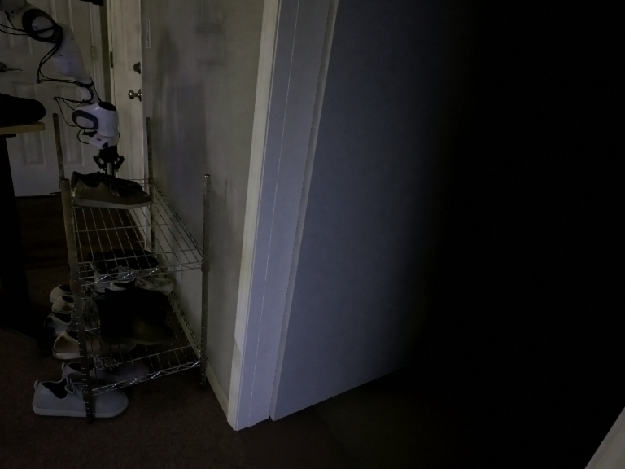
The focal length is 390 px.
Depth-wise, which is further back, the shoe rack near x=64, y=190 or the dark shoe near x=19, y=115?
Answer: The dark shoe
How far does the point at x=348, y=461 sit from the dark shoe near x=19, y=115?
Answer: 1.60 m
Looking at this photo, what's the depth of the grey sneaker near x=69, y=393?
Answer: 1.36 m
